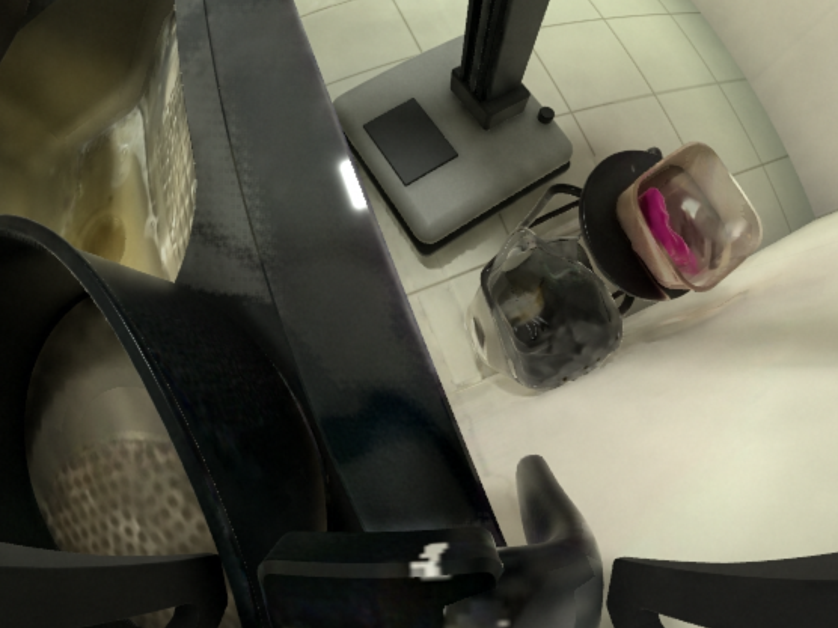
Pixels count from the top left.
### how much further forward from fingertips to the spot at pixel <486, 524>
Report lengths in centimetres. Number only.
5.3

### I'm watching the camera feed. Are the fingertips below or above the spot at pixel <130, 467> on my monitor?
Below

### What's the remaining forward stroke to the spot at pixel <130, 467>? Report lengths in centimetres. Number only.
6.8

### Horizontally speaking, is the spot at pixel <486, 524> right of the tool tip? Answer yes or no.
Yes

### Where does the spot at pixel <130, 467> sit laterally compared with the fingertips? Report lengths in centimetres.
left 12.8

